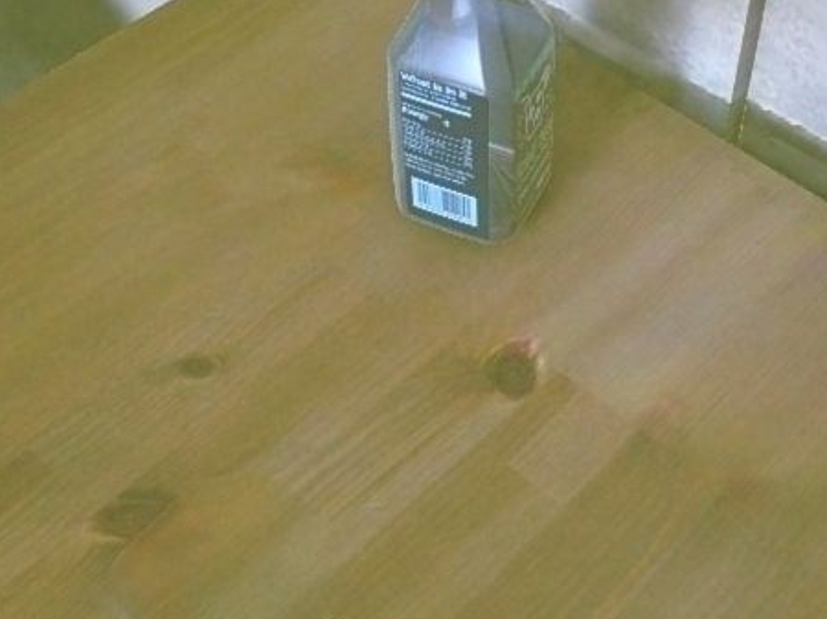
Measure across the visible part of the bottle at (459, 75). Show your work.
True span ≈ 7.9 cm
Edges: (387, 75), (552, 75)
Apparent span = 552 - 387 = 165 px
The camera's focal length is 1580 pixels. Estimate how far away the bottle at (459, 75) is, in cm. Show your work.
Depth = focal length * true span / apparent span = 1580 * 7.9 / 165 = 75.6 cm
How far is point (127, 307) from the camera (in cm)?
74.0
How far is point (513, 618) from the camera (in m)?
0.633
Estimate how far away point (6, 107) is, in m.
0.834
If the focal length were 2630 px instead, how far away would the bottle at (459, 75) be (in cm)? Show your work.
Depth = focal length * true span / apparent span = 2630 * 7.9 / 165 = 125.9 cm
